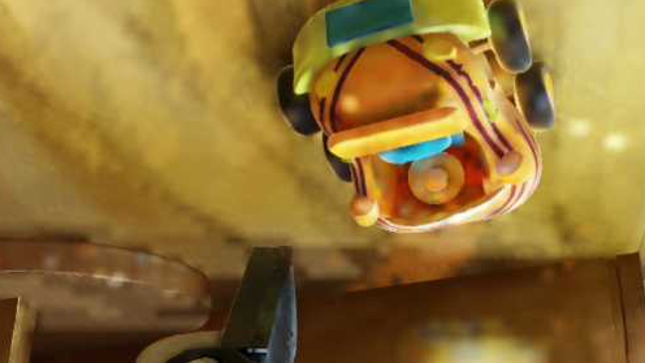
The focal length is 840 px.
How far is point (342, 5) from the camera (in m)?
0.297
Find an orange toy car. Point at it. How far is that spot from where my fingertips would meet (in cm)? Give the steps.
Where the fingertips would meet: at (508, 260), depth ~ 17.0 cm
Orange toy car: at (372, 86), depth ~ 28.1 cm
Ahead = object depth - fingertip depth = 28.1 - 17.0 = 11.1 cm
Right of the fingertips ~ -3.2 cm
Down from the fingertips ~ -4.2 cm
Straight-line distance = sqrt(ahead**2 + right**2 + down**2) = sqrt(11.1**2 + (-3.2)**2 + (-4.2)**2) = 12.3 cm
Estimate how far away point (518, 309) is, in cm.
52.8
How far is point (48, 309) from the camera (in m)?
0.462
